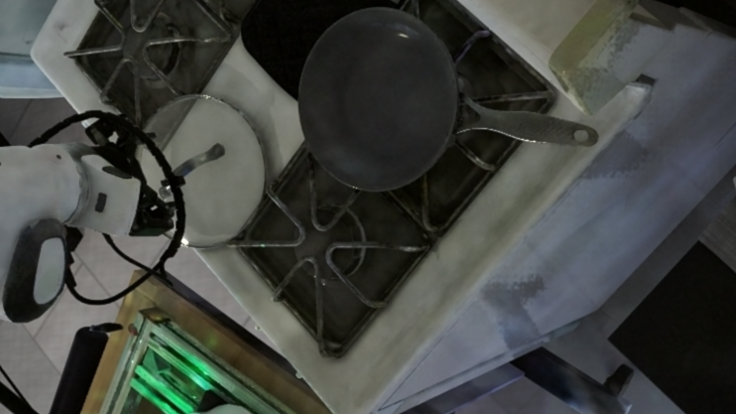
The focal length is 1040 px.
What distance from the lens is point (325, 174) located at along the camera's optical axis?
1.34 metres

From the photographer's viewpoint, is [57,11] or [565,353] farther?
[565,353]

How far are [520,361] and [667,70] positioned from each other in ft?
3.52

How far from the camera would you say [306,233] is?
4.344 feet

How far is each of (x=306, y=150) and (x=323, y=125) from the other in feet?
0.30

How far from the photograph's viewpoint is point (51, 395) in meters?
2.89

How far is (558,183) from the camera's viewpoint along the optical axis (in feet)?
3.79

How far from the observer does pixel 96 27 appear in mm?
1506

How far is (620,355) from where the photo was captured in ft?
6.81

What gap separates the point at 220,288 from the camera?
2.57 m

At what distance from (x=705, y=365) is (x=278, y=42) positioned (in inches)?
25.83

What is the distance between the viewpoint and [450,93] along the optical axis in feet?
3.87

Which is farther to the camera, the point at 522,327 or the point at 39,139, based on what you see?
the point at 522,327

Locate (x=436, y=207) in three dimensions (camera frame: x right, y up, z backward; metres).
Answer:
(0.083, -0.001, -1.265)

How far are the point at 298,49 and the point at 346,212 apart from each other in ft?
0.71

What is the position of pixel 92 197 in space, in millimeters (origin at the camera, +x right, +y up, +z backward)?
(-292, 10, -1097)

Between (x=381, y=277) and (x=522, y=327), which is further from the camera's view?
(x=522, y=327)
